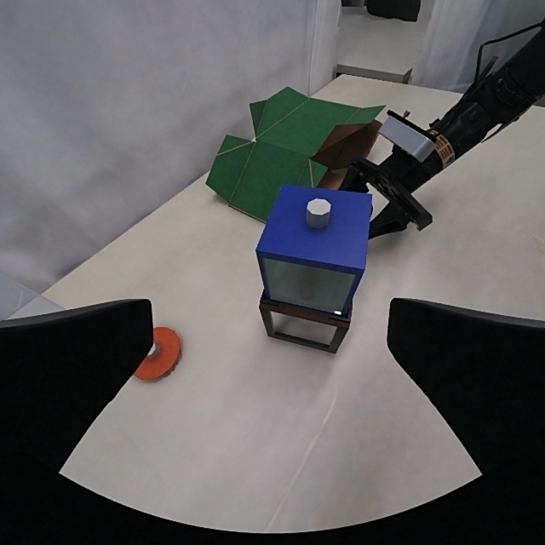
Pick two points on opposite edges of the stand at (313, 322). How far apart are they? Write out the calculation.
Real span ≈ 9.9 cm
Endpoints: (262, 317), (349, 327)
Apparent span = √((349 − 262)² + (327 − 317)²) = 88 px
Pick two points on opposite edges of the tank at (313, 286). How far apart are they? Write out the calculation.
Real span ≈ 8.4 cm
Endpoints: (261, 277), (354, 294)
Apparent span = √((354 − 261)² + (294 − 277)²) = 95 px
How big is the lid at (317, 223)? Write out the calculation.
Real span ≈ 8.3 cm
Endpoints: (270, 215), (368, 233)
Apparent span = √((368 − 270)² + (233 − 215)²) = 100 px
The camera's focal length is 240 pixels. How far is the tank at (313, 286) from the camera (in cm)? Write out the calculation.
Distance from the camera = focal length × real span ÷ apparent span = 240 × 8.4 ÷ 95 = 21.2 cm
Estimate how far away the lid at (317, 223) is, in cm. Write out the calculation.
Distance from the camera = focal length × real span ÷ apparent span = 240 × 8.3 ÷ 100 = 19.9 cm
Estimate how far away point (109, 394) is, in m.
0.074
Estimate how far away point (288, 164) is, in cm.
43.9
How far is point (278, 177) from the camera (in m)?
0.447
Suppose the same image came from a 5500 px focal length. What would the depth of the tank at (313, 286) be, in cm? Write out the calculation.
Distance from the camera = focal length × real span ÷ apparent span = 5500 × 8.4 ÷ 95 = 486.3 cm
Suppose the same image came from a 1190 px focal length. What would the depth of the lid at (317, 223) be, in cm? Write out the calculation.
Distance from the camera = focal length × real span ÷ apparent span = 1190 × 8.3 ÷ 100 = 98.8 cm
